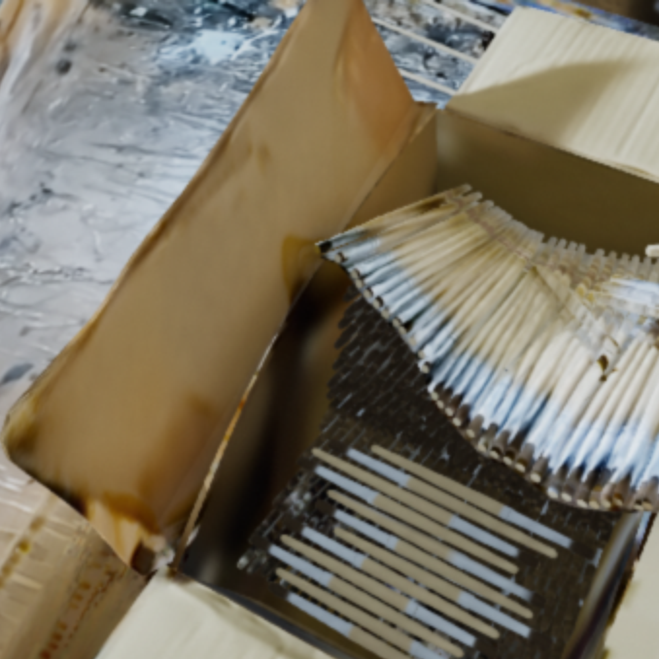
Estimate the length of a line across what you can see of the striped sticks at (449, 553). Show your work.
Actual size ≈ 12.9 cm
Opposite edges: (328, 490), (544, 604)
Size in pixels = √((544 - 328)² + (604 - 490)²) = 244 px
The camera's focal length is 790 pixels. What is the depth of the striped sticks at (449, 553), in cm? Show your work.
Distance from the camera = focal length × actual size / size in pixels = 790 × 12.9 / 244 = 41.8 cm
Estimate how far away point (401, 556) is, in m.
0.431
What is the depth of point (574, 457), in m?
0.364
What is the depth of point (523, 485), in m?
0.430
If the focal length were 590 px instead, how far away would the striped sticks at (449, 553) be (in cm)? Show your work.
Distance from the camera = focal length × actual size / size in pixels = 590 × 12.9 / 244 = 31.2 cm
